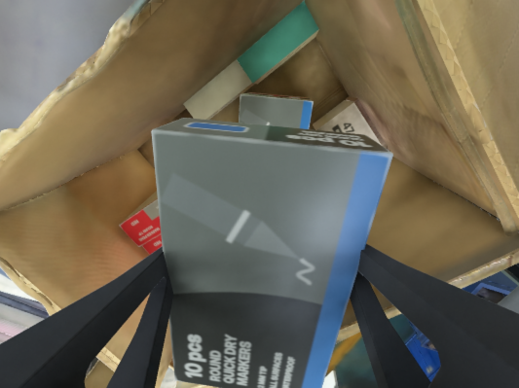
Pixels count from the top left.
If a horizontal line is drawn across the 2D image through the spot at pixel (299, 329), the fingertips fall above it.
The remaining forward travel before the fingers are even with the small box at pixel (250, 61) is 25 cm.
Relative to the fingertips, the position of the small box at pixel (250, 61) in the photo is higher.
